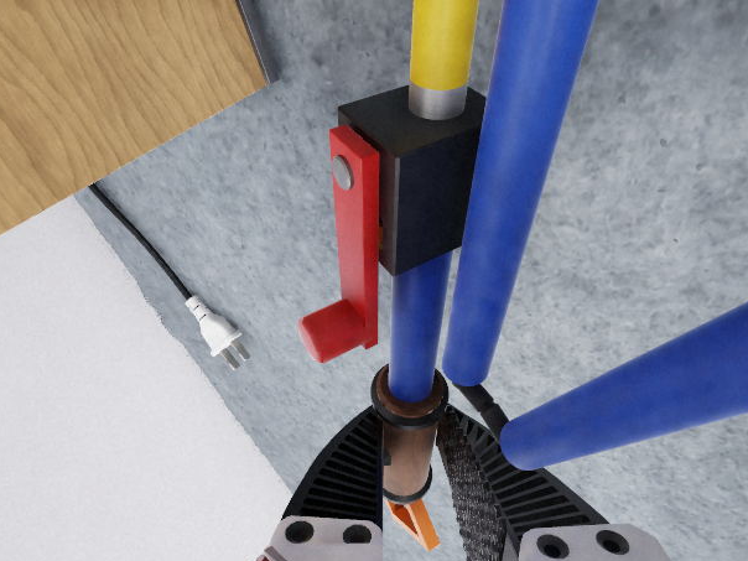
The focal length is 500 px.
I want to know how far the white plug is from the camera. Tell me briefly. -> 31.9cm, roughly.
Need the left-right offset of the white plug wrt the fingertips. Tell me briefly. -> Roughly 9.9cm to the left.
